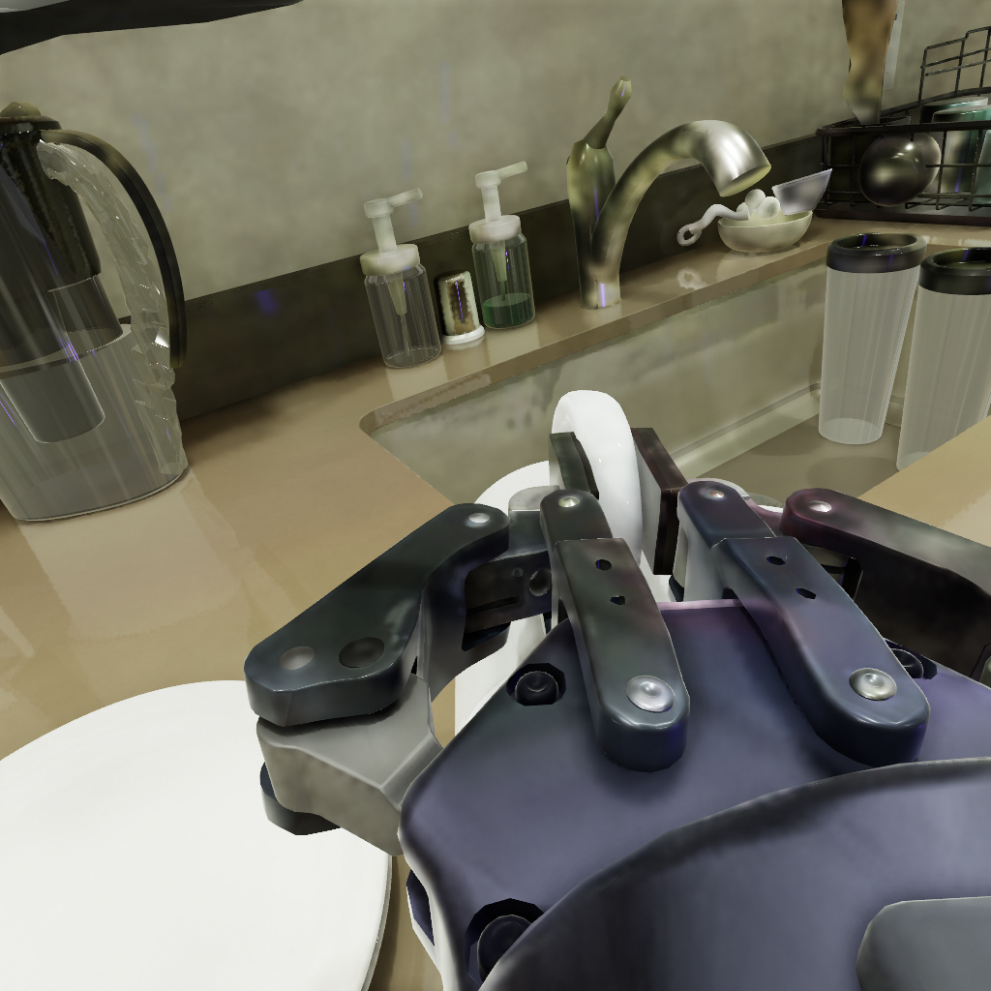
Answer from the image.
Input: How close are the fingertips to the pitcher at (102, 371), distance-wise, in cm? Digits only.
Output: 44.1
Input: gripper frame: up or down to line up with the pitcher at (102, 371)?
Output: down
